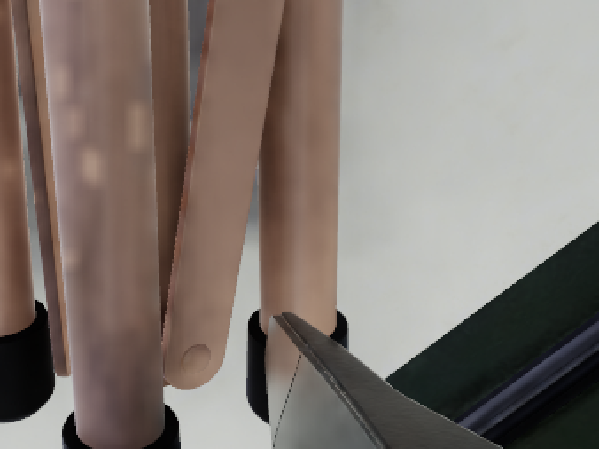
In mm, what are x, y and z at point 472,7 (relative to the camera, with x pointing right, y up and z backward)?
(32, 40, -214)

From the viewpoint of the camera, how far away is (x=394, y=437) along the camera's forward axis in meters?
0.100

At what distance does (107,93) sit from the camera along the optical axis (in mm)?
132

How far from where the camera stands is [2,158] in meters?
0.172

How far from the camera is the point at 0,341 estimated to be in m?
0.183

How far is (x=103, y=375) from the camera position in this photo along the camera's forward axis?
0.149 m

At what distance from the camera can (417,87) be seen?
221mm

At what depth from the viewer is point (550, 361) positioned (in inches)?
10.91

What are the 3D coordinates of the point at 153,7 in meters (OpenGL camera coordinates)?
(-0.020, 0.029, -0.153)

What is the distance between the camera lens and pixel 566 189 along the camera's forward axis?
0.237 metres

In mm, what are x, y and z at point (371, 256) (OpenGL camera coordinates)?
(15, -7, -239)

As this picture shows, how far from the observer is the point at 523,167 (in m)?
0.233
